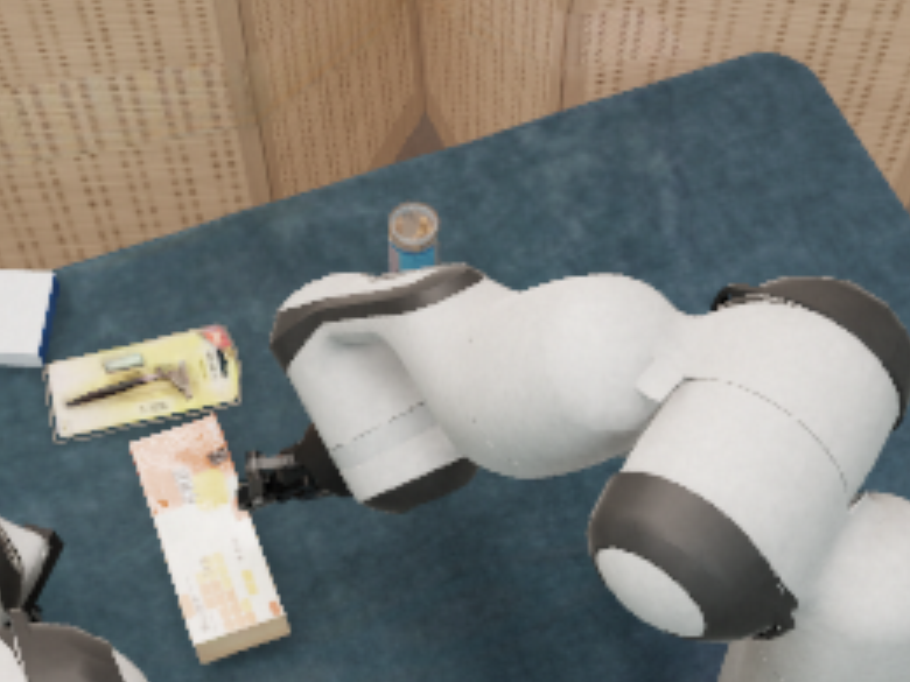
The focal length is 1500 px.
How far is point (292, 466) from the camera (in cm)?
125.9
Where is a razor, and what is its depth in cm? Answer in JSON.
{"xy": [197, 368], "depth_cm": 156.4}
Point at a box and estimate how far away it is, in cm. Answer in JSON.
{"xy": [250, 617], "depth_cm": 139.4}
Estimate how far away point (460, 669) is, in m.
1.437
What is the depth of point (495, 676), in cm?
143.6
